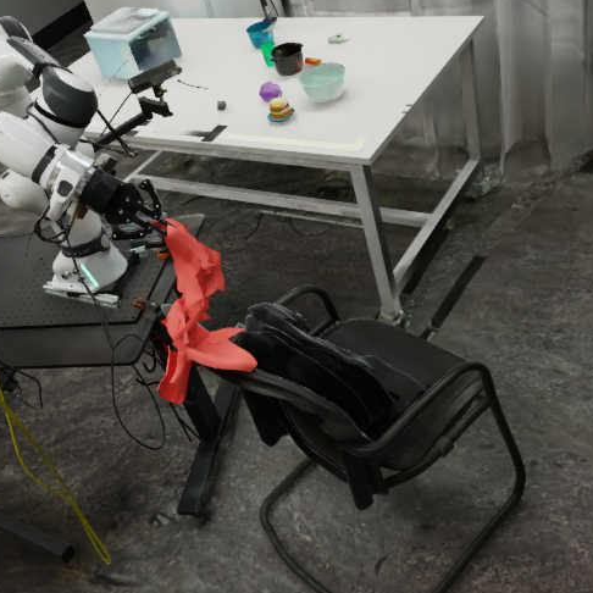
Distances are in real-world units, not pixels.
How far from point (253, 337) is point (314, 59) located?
1491mm

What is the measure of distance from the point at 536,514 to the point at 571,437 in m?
0.287

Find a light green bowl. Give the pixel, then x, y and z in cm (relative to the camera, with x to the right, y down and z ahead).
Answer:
(320, 90), at (8.0, -68.5, 242.0)

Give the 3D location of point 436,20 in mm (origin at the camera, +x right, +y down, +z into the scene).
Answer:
(532, -1052, 2749)

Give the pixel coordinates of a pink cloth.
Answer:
(192, 264)

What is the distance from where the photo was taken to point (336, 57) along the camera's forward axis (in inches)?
107.11

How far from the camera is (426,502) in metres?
2.160

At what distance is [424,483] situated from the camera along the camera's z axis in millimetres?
2207

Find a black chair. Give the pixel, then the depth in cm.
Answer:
(437,434), 173.6 cm

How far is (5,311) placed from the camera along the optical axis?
2093 millimetres

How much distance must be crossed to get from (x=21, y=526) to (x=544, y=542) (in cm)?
163.2

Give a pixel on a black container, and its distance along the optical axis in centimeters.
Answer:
(291, 64), 266.2 centimeters

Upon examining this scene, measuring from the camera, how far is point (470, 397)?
1795 mm

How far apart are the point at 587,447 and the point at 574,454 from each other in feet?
0.157

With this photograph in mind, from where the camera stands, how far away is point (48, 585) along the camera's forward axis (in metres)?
2.289

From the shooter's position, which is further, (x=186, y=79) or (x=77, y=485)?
(x=186, y=79)

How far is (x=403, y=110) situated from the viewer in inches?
90.78

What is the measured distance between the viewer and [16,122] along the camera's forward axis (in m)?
1.257

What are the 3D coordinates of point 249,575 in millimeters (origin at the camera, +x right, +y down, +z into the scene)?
(-136, 812, 2136)

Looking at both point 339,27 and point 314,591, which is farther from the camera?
point 339,27

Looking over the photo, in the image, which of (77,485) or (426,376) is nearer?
(426,376)
